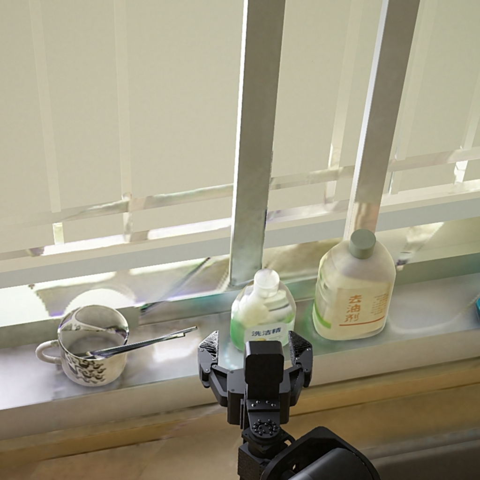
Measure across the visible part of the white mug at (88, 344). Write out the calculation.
Actual size ≈ 12.1 cm
Endpoints: (68, 377), (112, 307)
Size in the image = √((112 - 68)² + (377 - 307)²) = 83 px
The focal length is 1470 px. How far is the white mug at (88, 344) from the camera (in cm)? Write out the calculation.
Distance from the camera = focal length × actual size / size in the image = 1470 × 12.1 / 83 = 214.3 cm
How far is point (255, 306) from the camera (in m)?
2.09
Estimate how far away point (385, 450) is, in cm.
224.6
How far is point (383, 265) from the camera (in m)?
2.07
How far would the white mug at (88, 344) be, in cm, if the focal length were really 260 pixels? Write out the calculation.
Distance from the camera = focal length × actual size / size in the image = 260 × 12.1 / 83 = 37.9 cm
